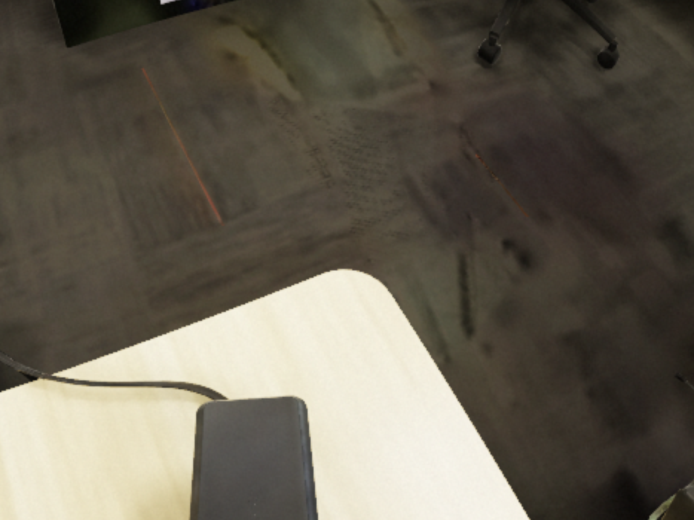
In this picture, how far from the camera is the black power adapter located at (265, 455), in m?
approx. 0.15 meters
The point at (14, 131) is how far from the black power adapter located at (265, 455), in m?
approx. 1.52 meters
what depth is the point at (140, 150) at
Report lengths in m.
approx. 1.39 meters
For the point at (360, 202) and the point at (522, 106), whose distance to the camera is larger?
the point at (522, 106)
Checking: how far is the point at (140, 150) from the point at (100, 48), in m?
approx. 0.43 meters
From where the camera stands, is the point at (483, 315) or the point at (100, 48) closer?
the point at (483, 315)
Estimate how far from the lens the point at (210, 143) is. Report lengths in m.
approx. 1.42 meters
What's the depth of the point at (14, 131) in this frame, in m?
approx. 1.39 meters
